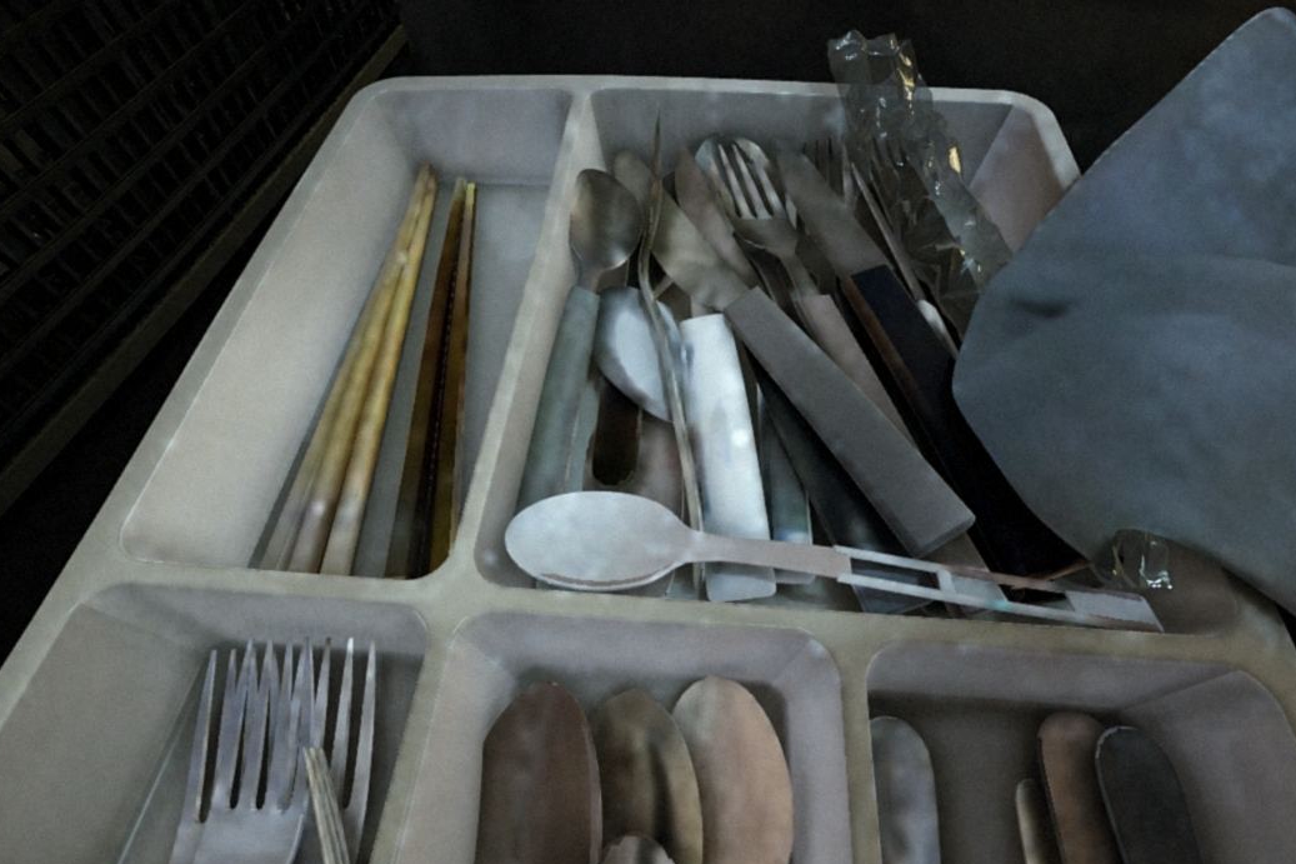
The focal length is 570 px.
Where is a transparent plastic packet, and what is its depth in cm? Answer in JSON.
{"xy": [916, 209], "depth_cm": 21.1}
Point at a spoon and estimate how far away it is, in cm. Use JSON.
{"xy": [548, 753], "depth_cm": 14.5}
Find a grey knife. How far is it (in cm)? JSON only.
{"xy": [816, 376], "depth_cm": 17.4}
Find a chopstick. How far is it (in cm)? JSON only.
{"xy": [344, 529], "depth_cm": 18.0}
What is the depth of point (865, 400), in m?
0.166
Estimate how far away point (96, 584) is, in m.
0.138
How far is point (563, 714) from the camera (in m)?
0.145
